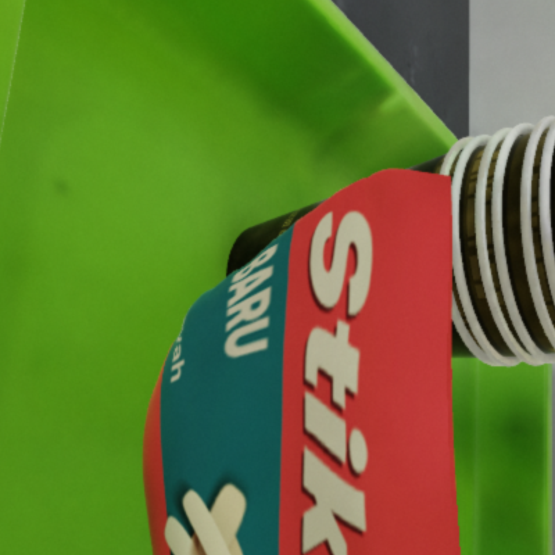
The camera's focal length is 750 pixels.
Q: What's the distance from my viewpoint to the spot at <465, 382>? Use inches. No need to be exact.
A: ~17 inches
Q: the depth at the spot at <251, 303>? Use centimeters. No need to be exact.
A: ~12 centimeters
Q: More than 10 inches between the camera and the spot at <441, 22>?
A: Yes
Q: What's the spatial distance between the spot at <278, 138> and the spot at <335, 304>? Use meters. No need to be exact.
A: ~0.21 meters
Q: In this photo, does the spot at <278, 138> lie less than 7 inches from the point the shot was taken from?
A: No
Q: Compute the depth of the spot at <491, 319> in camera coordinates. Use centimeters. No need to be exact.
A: ~21 centimeters
